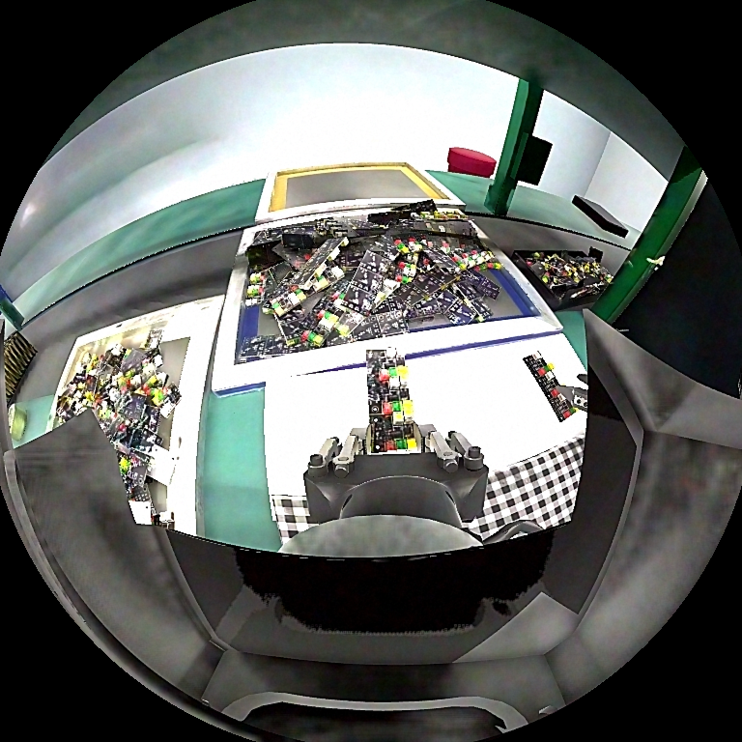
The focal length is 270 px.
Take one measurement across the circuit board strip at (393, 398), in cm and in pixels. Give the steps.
True span ≈ 3.9 cm
Endpoints: (368, 400), (409, 397)
Apparent span = √((409 - 368)² + (400 - 397)²) = 41 px
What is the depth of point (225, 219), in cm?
54.0
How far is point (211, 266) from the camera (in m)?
0.458
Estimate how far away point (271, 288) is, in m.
0.407
